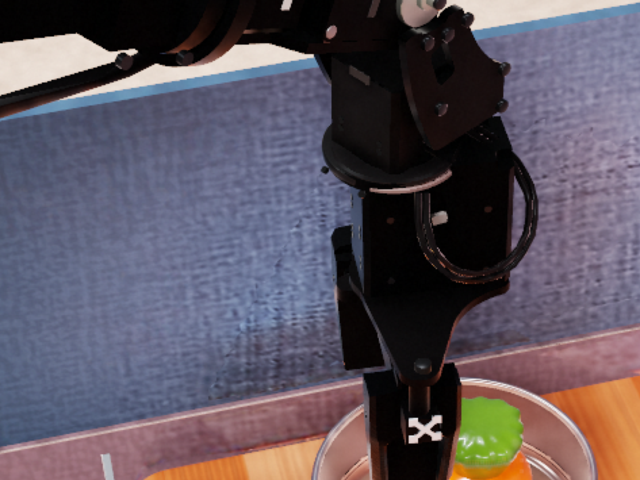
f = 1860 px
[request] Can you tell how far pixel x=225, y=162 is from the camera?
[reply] About 25.0 inches
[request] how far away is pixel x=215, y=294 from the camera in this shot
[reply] About 26.4 inches
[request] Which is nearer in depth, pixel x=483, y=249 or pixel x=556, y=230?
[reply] Pixel x=483, y=249
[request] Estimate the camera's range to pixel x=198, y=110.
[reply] About 24.4 inches
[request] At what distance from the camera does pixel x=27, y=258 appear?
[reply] About 25.3 inches
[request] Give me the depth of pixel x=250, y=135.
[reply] About 24.8 inches
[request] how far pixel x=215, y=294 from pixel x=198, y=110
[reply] About 3.2 inches
